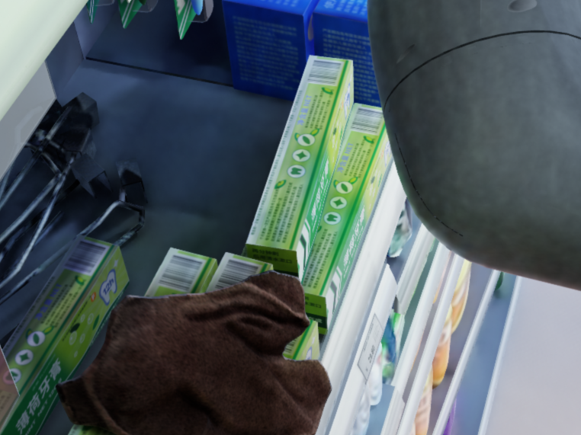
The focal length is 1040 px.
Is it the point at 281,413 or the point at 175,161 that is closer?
the point at 281,413

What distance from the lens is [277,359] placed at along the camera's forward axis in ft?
2.114

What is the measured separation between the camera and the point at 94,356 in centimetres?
74.0

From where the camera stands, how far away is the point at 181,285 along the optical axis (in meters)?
0.663

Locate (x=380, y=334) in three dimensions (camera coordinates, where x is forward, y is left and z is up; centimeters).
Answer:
(100.9, -8.7, -11.4)

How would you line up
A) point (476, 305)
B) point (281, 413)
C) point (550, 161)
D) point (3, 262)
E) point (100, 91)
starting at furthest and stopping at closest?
point (476, 305) > point (100, 91) > point (3, 262) > point (281, 413) > point (550, 161)

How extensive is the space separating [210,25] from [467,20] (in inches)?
20.76

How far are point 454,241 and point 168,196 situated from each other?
388mm

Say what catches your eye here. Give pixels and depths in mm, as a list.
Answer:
- brown cloth [187,343]: 601 mm

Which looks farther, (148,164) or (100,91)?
(100,91)

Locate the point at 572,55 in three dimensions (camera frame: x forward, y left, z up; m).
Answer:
(0.468, -0.128, 0.073)

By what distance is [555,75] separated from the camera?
1.503 feet

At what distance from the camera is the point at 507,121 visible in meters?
0.451

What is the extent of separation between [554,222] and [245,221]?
1.270ft

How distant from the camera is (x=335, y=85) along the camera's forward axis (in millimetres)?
770

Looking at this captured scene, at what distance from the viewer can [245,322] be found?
0.628 meters

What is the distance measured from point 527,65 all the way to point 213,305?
258mm

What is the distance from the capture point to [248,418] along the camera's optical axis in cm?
62.0
